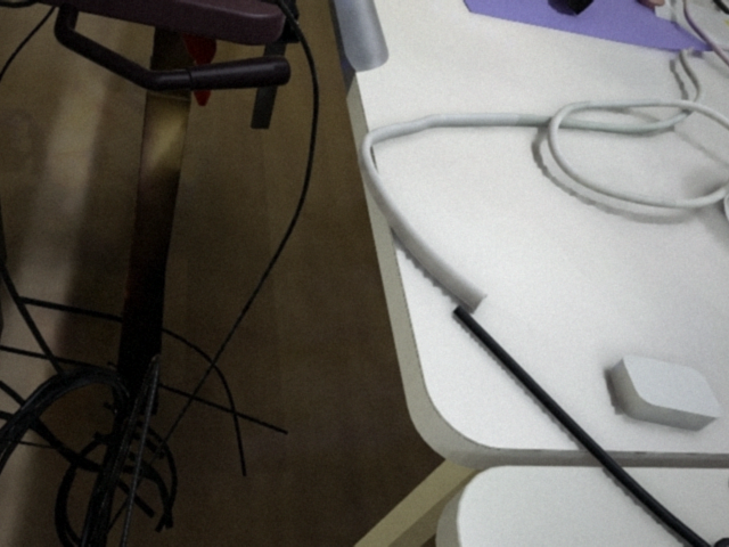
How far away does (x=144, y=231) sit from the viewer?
1.032 meters

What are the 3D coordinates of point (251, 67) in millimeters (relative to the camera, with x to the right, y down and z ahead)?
(-79, -144, 452)

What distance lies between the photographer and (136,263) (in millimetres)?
1086

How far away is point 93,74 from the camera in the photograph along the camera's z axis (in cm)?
153.9

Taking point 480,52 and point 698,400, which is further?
point 480,52

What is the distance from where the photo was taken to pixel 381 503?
106.4cm

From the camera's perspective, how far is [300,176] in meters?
1.535

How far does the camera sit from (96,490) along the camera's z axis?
0.672m

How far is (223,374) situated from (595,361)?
0.843 metres

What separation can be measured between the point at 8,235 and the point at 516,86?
0.985 m

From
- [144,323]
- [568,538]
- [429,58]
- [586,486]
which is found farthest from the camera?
[144,323]

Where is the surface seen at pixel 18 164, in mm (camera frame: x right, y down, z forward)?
(-692, -218, 1285)

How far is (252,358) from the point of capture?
116.5cm

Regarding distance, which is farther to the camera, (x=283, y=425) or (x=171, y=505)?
(x=283, y=425)

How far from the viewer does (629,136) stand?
1.924 ft

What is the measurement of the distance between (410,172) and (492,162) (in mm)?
77

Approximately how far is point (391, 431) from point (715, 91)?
0.732 meters
